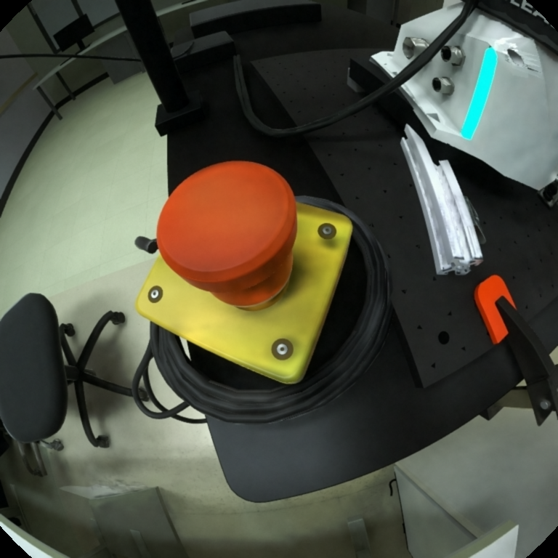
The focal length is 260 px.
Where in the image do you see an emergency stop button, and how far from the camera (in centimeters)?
[276,262], 6.2 centimeters

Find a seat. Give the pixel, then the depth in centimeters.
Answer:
(59, 447), 74.8 centimeters

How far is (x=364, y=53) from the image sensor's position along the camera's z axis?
288 millimetres

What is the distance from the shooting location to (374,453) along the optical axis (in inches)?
4.95

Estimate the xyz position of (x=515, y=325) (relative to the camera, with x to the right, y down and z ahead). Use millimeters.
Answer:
(152, 30, 113)

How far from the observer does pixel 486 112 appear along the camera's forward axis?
4.04 inches

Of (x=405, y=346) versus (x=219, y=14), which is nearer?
(x=405, y=346)

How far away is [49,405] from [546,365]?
92.2 cm

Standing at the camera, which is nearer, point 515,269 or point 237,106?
point 515,269

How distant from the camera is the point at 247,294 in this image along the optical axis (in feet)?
0.248

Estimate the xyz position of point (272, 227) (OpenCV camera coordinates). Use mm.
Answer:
(-1, -12, 59)

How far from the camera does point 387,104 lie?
0.606 ft

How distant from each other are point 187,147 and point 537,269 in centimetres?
35.9

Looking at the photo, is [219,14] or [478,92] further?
[219,14]

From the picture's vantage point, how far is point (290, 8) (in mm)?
376

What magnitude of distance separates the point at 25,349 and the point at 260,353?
0.895 metres

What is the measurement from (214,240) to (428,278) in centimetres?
14.6

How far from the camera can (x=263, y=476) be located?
0.418ft

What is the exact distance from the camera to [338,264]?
10.5cm

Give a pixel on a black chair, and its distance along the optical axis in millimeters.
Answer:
[34, 316], 535 millimeters
